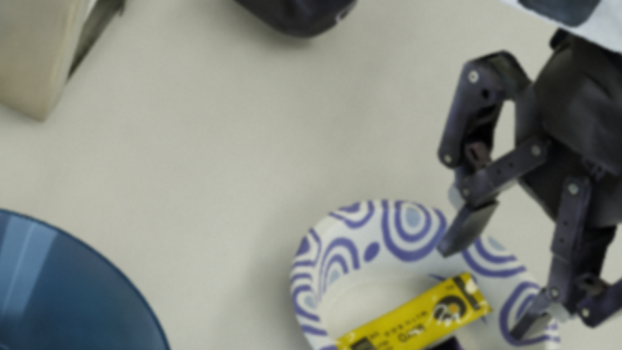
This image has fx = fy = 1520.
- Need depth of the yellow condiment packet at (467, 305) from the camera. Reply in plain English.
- Close to 83.6 cm.
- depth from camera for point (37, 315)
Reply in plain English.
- Somewhere near 72.1 cm.
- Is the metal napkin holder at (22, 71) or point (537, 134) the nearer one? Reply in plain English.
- Should be point (537, 134).
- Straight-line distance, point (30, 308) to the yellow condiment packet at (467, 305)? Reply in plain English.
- Straight line: 24.7 cm.
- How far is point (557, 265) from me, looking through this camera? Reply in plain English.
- I'd say 71.7 cm.
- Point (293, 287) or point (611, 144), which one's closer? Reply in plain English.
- Should be point (611, 144).
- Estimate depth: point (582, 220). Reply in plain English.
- Depth: 69.8 cm.
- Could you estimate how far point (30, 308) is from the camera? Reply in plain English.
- Point (30, 308) sits about 72.1 cm away.
